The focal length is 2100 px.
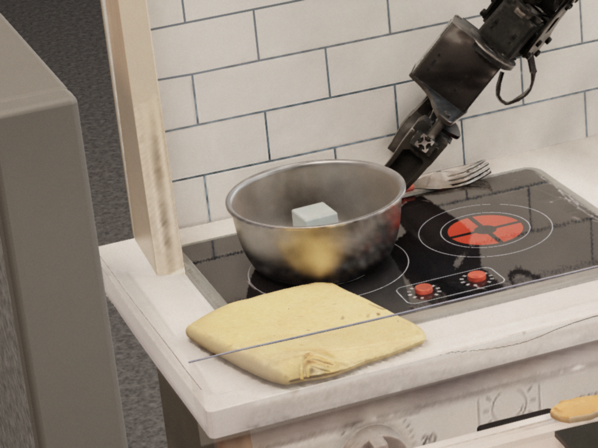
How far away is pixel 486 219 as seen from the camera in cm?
143.8

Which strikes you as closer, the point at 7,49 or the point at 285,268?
the point at 7,49

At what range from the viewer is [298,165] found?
56.38 inches

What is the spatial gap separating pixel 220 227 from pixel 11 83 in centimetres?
48.9

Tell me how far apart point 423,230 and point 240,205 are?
0.128m

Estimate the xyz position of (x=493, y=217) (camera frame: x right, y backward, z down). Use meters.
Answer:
(0.133, -1.439, -0.005)

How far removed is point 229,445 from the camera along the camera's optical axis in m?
1.245

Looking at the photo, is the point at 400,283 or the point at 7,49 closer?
the point at 7,49

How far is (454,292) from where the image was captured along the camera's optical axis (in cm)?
133.2

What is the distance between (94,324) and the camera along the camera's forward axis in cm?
101.8

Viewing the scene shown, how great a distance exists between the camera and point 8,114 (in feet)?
3.178

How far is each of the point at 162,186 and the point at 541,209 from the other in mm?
263

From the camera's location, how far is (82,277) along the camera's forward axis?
100.8 cm

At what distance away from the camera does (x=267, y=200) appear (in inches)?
56.22

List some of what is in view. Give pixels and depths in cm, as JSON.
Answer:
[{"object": "silver metal pot", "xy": [270, 222], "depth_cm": 143.0}, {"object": "fork", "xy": [436, 177], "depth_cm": 150.9}]

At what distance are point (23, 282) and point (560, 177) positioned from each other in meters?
0.604

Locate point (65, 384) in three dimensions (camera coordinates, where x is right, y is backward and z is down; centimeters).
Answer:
(-11.4, -102.4, 7.8)

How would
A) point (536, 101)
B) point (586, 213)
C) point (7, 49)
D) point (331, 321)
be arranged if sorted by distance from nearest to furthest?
point (7, 49), point (331, 321), point (586, 213), point (536, 101)
